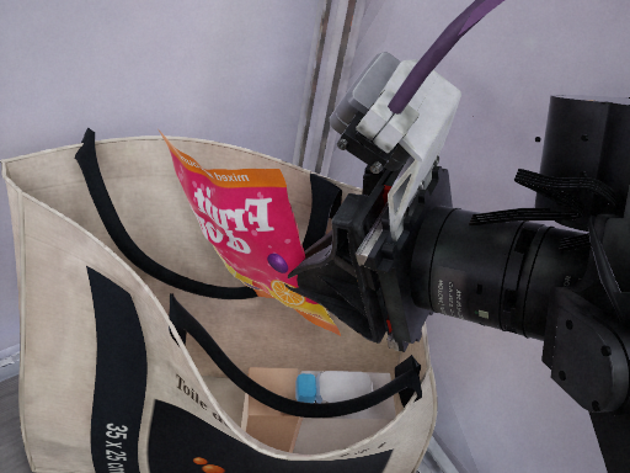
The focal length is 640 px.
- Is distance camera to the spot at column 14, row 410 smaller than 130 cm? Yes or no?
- Yes.
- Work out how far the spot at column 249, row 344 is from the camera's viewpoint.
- The spot at column 249, row 344 sits about 61 cm away.
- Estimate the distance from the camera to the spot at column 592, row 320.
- Roughly 24 cm from the viewpoint.
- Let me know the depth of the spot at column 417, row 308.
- I'd estimate 35 cm.
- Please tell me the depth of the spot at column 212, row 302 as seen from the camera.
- The camera is 57 cm from the spot at column 212, row 302.
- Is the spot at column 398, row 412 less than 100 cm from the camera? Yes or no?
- Yes.
